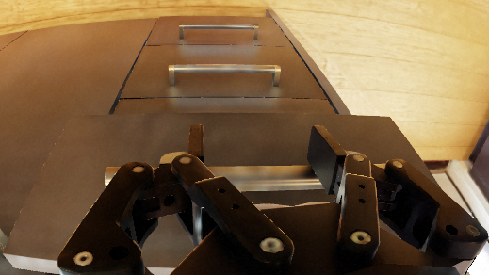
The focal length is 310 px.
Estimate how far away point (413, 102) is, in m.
1.086
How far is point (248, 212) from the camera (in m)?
0.087
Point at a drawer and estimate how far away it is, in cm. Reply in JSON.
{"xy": [266, 66], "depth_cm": 45.3}
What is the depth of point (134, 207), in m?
0.122
